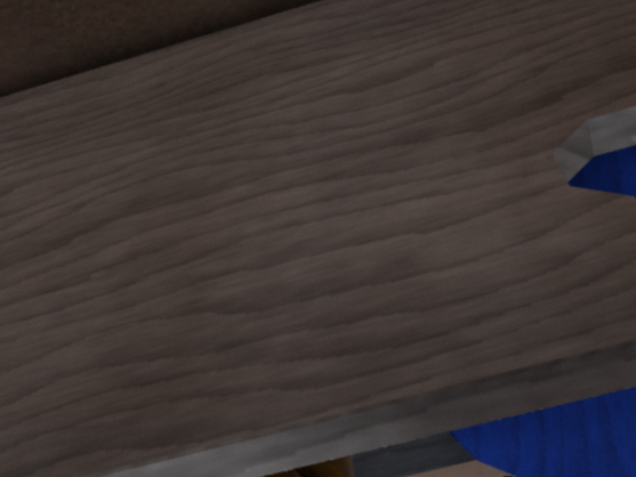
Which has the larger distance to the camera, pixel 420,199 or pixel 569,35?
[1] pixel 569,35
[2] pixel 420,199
1
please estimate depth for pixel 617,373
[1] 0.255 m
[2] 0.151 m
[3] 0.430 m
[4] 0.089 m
4
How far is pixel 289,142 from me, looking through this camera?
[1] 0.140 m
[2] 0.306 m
1
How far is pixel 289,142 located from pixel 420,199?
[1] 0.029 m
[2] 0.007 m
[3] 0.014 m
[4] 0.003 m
1
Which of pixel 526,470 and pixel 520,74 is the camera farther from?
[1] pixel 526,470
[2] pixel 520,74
1
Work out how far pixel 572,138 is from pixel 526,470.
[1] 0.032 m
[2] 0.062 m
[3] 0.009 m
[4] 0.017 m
2
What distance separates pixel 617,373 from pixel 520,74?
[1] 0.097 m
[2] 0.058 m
2
